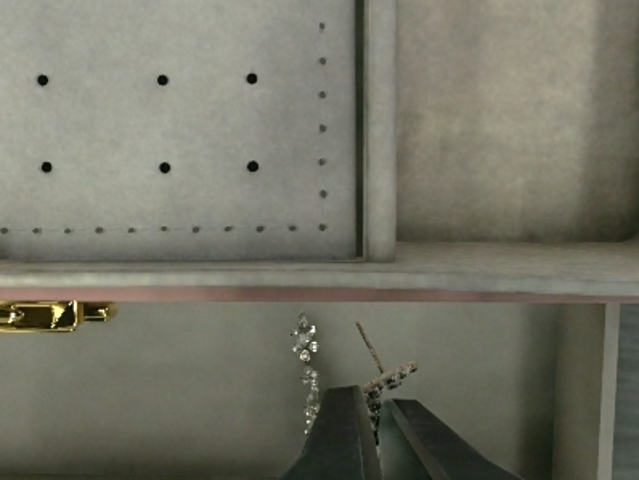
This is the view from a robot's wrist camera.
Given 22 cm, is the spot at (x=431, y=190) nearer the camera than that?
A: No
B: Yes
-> B
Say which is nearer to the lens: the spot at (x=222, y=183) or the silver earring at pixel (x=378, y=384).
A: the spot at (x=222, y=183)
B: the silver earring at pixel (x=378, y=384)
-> A
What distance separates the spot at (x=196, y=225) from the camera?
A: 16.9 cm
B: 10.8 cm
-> B
